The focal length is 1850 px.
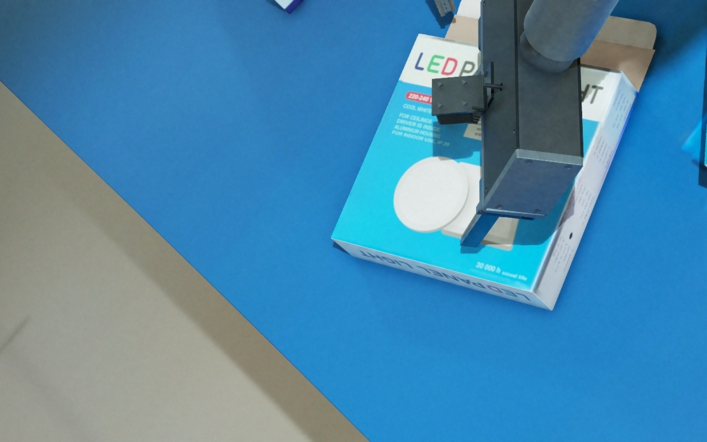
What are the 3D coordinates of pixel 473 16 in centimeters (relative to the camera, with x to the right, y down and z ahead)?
(9.4, -16.0, 145.1)

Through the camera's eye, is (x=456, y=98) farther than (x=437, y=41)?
No

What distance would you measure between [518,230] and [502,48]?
181 mm

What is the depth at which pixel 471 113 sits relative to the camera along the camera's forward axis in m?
1.207

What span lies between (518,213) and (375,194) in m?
0.222

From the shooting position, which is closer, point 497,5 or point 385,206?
point 497,5

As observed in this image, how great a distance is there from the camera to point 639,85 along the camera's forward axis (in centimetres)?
135.6

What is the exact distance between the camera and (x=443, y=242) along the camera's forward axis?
133.8 centimetres

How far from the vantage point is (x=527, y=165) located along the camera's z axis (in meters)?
1.122

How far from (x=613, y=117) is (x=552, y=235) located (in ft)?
0.333

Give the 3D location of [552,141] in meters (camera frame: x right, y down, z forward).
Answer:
(0.121, -0.049, 1.123)

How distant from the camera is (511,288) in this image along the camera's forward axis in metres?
1.302

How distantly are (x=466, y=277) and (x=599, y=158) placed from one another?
0.128m

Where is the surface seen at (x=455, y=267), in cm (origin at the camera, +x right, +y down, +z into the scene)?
(7.3, 3.3, 132.5)

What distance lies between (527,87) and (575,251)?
222mm

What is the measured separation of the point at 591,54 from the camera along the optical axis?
1.386 m

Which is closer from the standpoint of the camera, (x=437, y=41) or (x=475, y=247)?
(x=475, y=247)

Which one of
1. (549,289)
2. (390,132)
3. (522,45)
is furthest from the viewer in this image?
(390,132)

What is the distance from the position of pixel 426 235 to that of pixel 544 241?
9.4 cm

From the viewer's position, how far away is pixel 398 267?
4.544 feet

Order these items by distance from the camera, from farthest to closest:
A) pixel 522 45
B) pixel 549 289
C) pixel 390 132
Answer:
1. pixel 390 132
2. pixel 549 289
3. pixel 522 45

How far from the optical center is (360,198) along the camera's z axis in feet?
4.553

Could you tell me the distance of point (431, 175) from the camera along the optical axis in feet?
4.483
